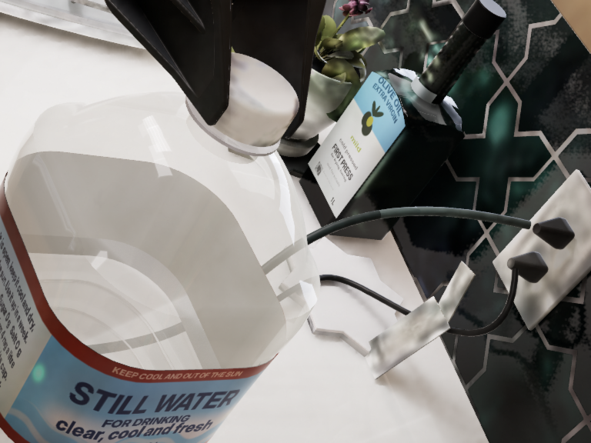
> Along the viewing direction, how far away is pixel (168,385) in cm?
43.5
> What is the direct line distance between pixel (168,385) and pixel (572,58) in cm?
63.2
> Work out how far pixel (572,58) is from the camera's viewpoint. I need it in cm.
94.2
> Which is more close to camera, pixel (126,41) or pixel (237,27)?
pixel (237,27)
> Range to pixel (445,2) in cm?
110.8
